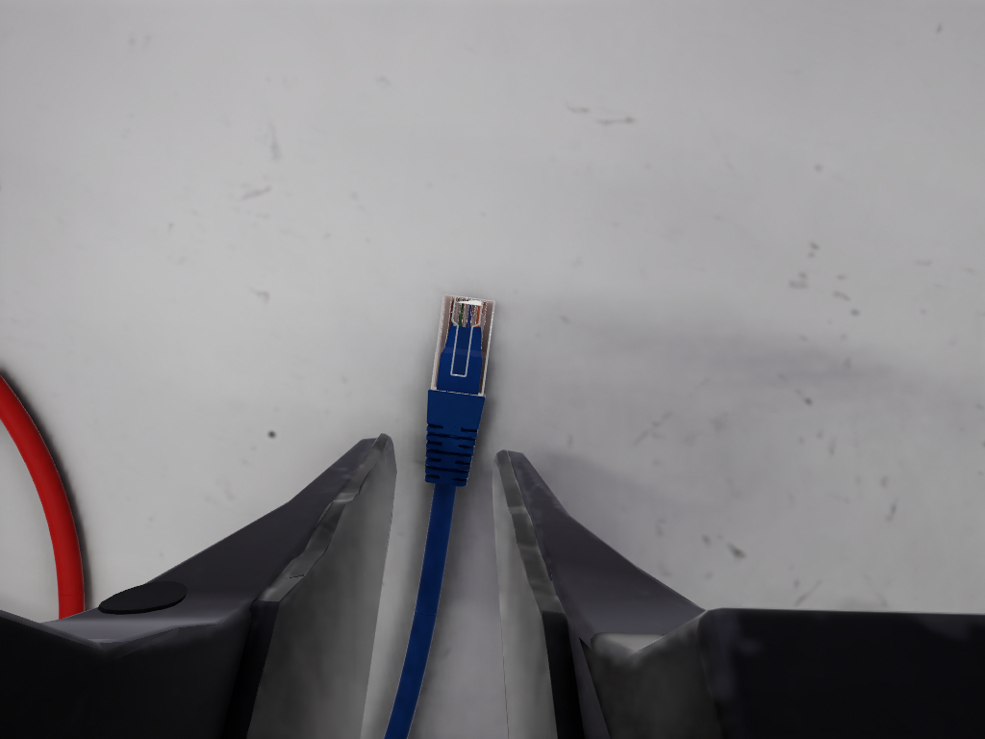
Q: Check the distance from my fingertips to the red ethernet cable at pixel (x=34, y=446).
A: Approximately 10.0 cm
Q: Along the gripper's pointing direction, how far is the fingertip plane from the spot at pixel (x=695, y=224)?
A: Approximately 6.0 cm
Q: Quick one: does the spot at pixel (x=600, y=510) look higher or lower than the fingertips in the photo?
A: Lower
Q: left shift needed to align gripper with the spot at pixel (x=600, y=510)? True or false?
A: False
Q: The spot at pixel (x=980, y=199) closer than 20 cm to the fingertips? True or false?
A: True
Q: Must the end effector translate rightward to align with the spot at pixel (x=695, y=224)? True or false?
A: True
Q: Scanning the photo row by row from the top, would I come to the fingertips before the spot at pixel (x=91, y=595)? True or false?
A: True
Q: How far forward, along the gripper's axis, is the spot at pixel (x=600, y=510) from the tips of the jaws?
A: Approximately 0.9 cm
